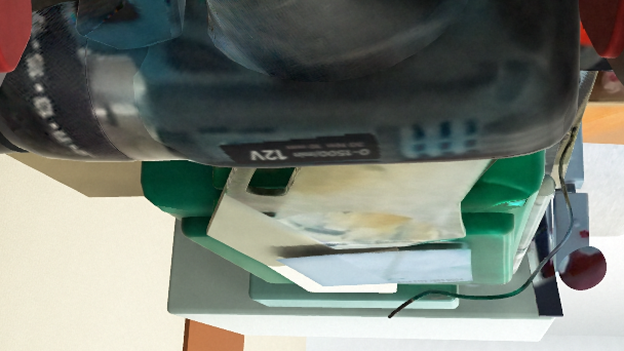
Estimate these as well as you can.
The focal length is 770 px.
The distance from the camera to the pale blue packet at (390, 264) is 25 inches.
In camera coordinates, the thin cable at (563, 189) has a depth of 29 inches.
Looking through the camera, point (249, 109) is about 8 inches away.
